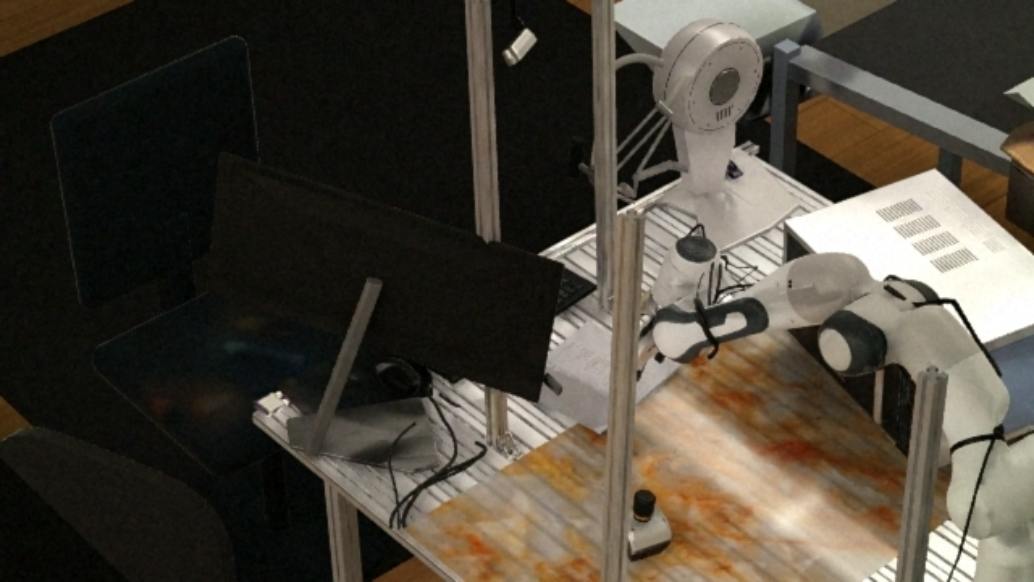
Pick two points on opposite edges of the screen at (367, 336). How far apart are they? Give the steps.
Real size ≈ 61.2 cm
Opposite edges: (206, 284), (541, 393)
Size in pixels = sqrt((541 - 206)^2 + (393 - 284)^2) = 352 px
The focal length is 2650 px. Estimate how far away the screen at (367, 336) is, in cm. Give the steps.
Distance = focal length * real size / size in pixels = 2650 * 61.2 / 352 = 460.7 cm
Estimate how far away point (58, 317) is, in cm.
607.6
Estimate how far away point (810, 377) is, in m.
4.71
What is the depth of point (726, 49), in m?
4.92
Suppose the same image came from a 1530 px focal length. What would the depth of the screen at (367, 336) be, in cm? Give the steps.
Distance = focal length * real size / size in pixels = 1530 * 61.2 / 352 = 266.0 cm
